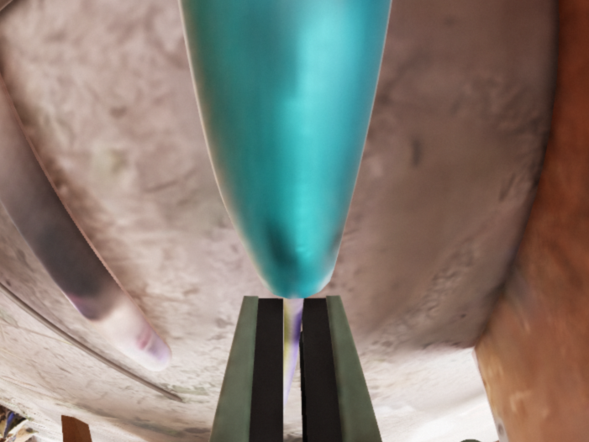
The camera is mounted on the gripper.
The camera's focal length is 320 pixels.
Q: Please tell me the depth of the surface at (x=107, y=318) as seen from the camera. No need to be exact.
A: Depth: 14 cm.
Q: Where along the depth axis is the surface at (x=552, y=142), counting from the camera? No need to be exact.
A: The surface at (x=552, y=142) sits about 13 cm away.
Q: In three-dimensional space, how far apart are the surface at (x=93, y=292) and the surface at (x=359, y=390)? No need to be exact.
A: It comes to 13 cm.
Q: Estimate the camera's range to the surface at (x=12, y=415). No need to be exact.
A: Its depth is about 56 cm.
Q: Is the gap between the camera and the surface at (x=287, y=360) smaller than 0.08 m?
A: no
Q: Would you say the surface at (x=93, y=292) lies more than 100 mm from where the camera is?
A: yes
